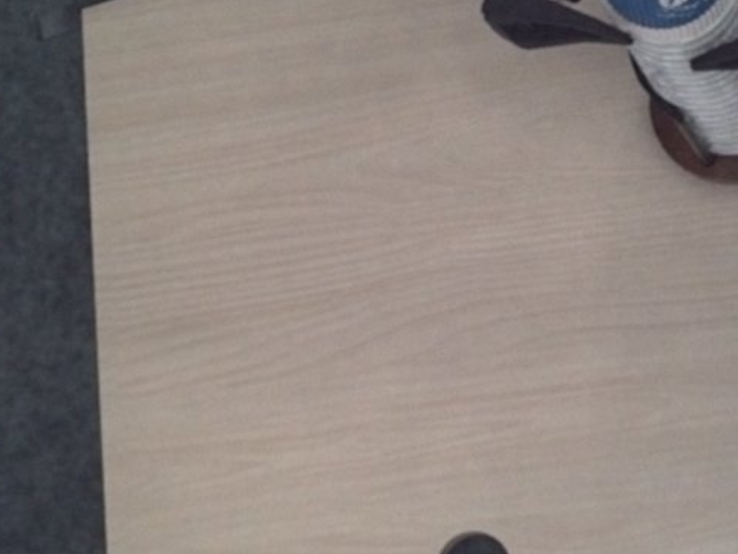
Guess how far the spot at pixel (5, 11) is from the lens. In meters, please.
About 2.67 metres from the camera.

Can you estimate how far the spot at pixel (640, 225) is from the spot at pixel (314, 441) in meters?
Roughly 0.26 metres in a straight line.

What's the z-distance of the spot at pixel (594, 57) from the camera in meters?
About 1.83 metres.

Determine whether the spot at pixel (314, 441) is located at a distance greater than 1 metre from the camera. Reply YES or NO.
YES

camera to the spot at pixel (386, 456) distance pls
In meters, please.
I'd estimate 1.82 metres.

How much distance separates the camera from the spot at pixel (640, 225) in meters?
That's 1.80 metres.

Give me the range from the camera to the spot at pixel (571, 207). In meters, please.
1.82 metres, roughly.

